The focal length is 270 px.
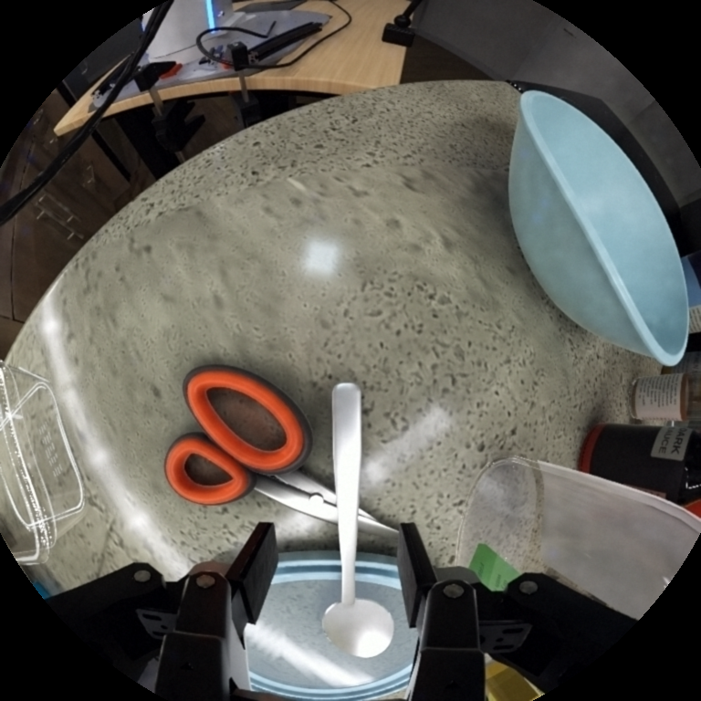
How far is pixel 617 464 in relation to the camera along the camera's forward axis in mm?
102

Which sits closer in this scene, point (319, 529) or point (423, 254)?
point (319, 529)

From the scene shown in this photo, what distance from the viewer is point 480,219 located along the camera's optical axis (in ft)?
0.493

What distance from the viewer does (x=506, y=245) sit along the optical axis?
0.150m

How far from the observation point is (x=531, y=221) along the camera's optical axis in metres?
0.106

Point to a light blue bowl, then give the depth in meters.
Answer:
(570, 212), 0.074 meters

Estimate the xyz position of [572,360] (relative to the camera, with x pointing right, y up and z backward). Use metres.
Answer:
(0.157, -0.007, -0.147)

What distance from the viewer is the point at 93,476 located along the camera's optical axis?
0.337ft

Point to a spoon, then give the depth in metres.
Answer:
(368, 623), 0.105 metres

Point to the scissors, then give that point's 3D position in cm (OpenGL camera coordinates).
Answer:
[215,440], at (-5.9, -3.9, -10.5)

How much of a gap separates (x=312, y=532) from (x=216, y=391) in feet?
0.284

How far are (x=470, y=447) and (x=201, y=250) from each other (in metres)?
0.183

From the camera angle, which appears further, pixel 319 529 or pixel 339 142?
pixel 339 142

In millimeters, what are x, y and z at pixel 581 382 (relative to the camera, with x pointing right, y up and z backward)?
(168, -24, -147)

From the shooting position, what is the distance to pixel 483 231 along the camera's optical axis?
5.87 inches

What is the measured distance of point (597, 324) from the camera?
0.100m

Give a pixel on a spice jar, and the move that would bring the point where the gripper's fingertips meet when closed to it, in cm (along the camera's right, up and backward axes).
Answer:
[649,392], offset (26.1, 3.9, -3.9)

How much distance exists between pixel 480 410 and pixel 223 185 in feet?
0.658

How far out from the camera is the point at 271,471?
0.354 ft

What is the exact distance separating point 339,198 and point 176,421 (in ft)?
0.493

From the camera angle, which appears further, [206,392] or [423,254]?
[423,254]
